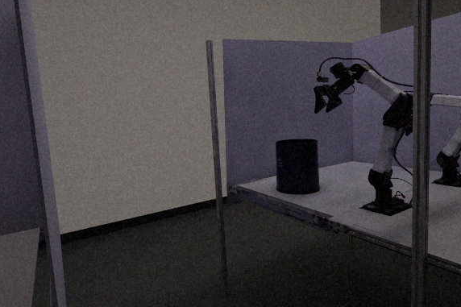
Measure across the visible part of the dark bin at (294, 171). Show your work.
Actual size: about 21.3 cm
Edge pixels: (276, 167), (318, 166)
Size in pixels = sqrt((318 - 276)^2 + (167 - 166)^2) = 42 px
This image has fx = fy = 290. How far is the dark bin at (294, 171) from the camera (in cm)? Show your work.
Distance from the camera = focal length * actual size / size in pixels = 290 * 21.3 / 42 = 147.1 cm
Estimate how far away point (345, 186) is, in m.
1.561
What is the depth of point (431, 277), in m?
1.962
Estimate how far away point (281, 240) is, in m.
2.665
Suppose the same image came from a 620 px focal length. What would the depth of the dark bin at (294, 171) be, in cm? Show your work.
Distance from the camera = focal length * actual size / size in pixels = 620 * 21.3 / 42 = 314.4 cm
